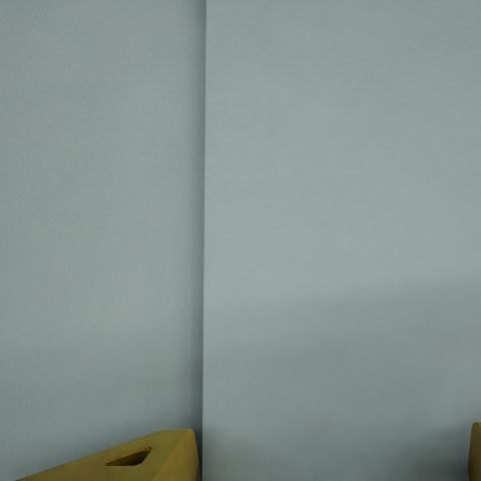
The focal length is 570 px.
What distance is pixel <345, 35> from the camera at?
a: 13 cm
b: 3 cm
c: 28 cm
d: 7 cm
a
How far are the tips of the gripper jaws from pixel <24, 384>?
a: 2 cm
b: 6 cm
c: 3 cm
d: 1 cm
b
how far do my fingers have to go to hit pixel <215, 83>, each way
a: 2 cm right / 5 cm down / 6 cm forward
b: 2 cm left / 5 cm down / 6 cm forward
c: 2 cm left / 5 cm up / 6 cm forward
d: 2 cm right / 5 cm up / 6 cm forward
c
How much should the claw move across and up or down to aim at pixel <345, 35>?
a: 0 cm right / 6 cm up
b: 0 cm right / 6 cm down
a
